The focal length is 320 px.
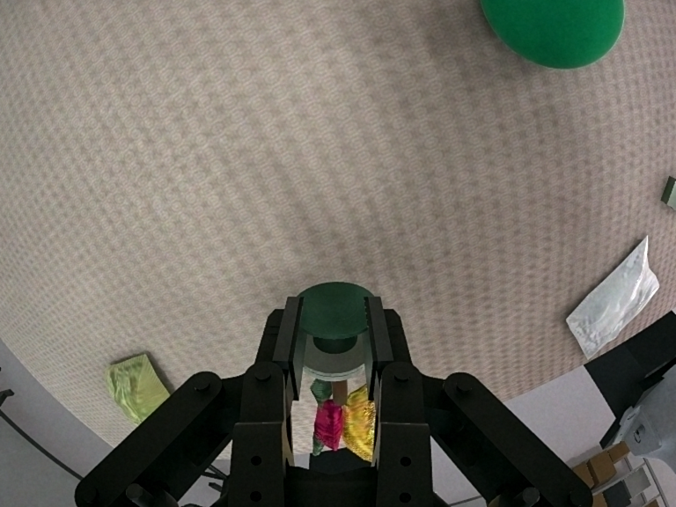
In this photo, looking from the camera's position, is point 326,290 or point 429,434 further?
point 326,290

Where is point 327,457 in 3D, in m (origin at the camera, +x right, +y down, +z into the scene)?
(-0.014, 0.279, 0.373)

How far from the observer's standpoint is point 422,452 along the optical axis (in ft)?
0.198

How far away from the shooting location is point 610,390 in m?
0.367

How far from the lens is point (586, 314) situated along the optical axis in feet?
0.630

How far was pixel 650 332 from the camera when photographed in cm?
31.8

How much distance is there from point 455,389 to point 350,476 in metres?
0.039

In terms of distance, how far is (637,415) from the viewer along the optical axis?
0.288m

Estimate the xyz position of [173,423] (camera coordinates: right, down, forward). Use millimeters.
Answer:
(-44, 46, 69)

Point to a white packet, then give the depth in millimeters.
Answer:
[636,280], 173 millimeters

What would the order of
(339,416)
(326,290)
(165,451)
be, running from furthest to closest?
(339,416) → (326,290) → (165,451)

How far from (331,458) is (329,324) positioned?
36.3 centimetres

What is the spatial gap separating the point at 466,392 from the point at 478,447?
0.024m

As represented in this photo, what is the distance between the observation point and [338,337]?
0.107m

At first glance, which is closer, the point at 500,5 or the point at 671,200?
the point at 500,5

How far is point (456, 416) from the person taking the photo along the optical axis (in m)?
0.078

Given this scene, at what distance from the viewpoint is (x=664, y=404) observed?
239 millimetres

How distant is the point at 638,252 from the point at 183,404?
0.295 m
